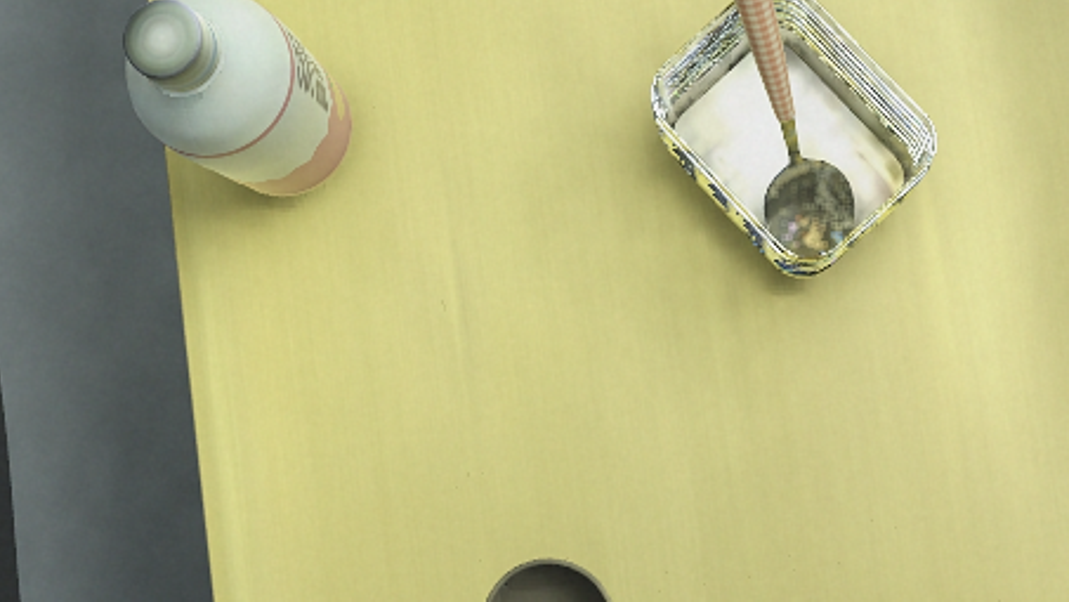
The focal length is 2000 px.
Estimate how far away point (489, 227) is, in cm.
88.2
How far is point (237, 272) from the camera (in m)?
0.896
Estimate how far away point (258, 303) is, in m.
0.893
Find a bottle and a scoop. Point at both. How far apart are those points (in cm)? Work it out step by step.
Bottle: at (300, 145), depth: about 81.4 cm
Scoop: at (817, 197), depth: about 84.7 cm
Offset in the image plane: about 21.7 cm
Depth offset = 84.7 - 81.4 = 3.3 cm
Straight-line distance = sqrt(offset in the image plane^2 + depth offset^2) = sqrt(21.7^2 + 3.3^2) = 21.9 cm
